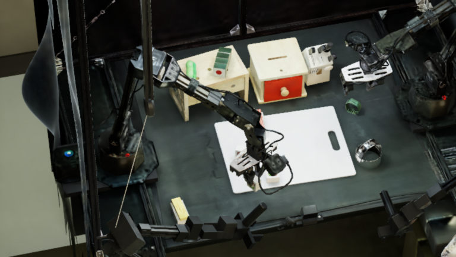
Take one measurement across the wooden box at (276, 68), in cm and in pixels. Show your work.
Physical span ≈ 18.4 cm
Endpoints: (272, 40), (282, 100)
Apparent span = √((282 − 272)² + (100 − 40)²) = 61 px
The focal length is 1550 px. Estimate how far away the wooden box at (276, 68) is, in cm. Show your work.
Depth = focal length × physical span / apparent span = 1550 × 18.4 / 61 = 467.5 cm
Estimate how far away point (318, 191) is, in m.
4.40
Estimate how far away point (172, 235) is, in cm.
389.9
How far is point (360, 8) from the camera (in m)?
4.88
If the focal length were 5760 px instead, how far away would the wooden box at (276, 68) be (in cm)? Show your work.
Depth = focal length × physical span / apparent span = 5760 × 18.4 / 61 = 1737.4 cm
